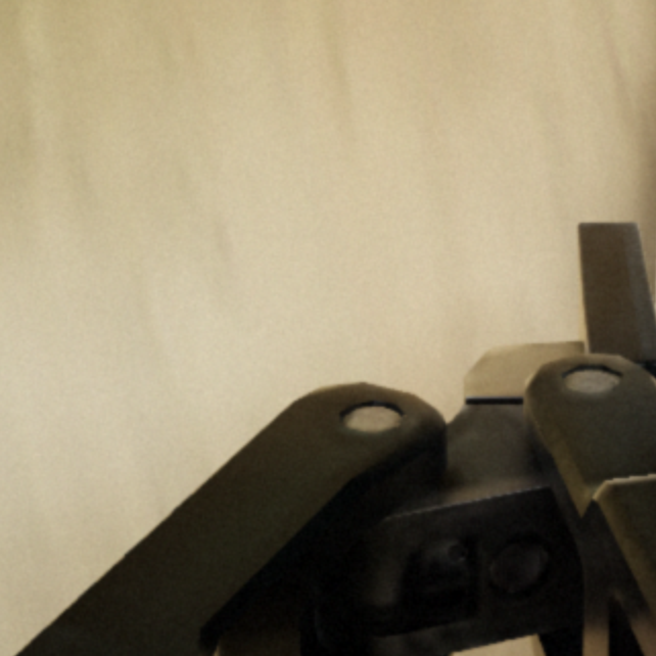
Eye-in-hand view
distance camera to point (493, 601)	0.13 m
distance from camera to point (160, 325)	0.20 m
point (493, 601) / point (229, 509) distance	0.03 m
camera range to point (413, 195)	0.20 m
straight-line distance point (242, 109) to point (356, 446)	0.09 m
distance from point (526, 483) to point (160, 325)	0.09 m
point (242, 109) z-depth	0.20 m
point (356, 446) depth from viewpoint	0.12 m
